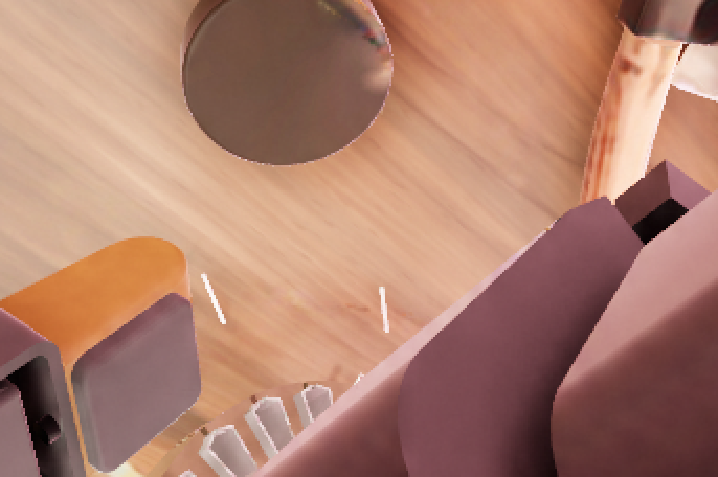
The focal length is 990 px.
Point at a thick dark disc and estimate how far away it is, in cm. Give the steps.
Location: (273, 76)
Endpoints: (180, 61), (391, 61)
Apparent size = 391 - 180 = 211 px
Physical size ~ 4.7 cm
Distance from the camera = focal length * physical size / apparent size = 990 * 4.7 / 211 = 22.1 cm
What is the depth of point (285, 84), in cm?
22.0
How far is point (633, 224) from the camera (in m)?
0.07
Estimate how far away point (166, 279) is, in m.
0.15
